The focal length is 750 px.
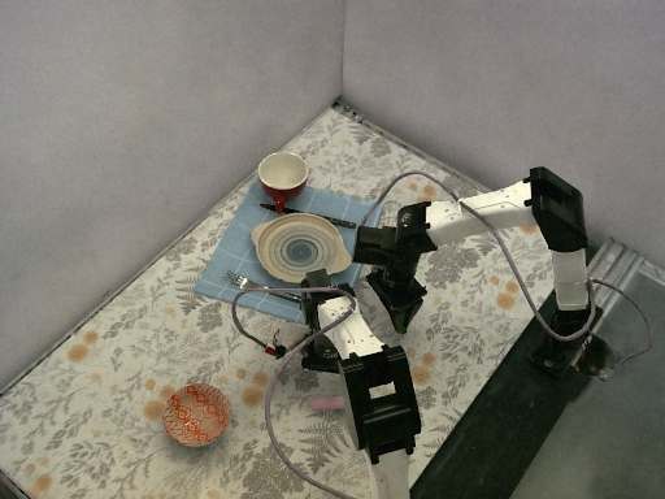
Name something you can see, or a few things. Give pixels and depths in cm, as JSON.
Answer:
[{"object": "plate", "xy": [295, 234], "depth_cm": 163.3}, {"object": "pink highlighter pen", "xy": [337, 403], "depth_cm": 139.4}, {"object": "dark red cup", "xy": [288, 177], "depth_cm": 172.3}, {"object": "patterned bowl", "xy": [185, 422], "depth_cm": 136.4}]

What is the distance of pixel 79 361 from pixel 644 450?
108.1 cm

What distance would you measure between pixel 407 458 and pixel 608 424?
56.6 centimetres

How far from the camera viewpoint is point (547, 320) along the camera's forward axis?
154.7 cm

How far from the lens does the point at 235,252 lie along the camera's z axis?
161.0 cm

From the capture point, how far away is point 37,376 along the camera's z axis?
1424 mm

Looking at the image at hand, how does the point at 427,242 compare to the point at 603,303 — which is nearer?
the point at 427,242

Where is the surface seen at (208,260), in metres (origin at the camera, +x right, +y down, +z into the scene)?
(-0.266, 0.024, 1.598)

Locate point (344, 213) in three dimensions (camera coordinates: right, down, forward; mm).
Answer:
(28, -81, 1684)

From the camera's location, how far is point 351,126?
6.083 feet

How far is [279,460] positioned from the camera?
52.76 inches

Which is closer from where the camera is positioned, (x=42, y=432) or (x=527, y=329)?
(x=42, y=432)

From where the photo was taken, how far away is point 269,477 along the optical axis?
1321 mm

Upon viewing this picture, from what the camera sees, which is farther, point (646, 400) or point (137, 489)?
point (646, 400)

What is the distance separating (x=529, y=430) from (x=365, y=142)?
31.25 inches

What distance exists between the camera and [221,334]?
1.491 m

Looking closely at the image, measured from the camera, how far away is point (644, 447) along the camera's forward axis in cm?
138.2

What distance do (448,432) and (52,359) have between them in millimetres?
772
